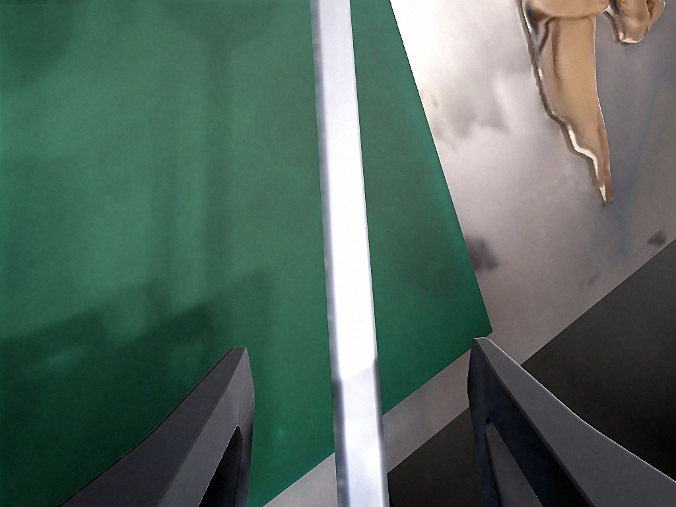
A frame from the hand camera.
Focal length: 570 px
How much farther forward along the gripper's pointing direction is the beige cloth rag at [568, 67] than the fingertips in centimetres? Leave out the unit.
26.4

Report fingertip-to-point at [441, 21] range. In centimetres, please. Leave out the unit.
24.2

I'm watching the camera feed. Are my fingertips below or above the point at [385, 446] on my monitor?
above

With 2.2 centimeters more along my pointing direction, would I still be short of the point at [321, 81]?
yes

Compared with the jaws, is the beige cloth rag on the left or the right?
right

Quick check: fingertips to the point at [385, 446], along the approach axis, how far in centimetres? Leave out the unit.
12.4

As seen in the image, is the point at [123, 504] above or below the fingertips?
below

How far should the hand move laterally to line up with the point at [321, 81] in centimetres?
left 0.8

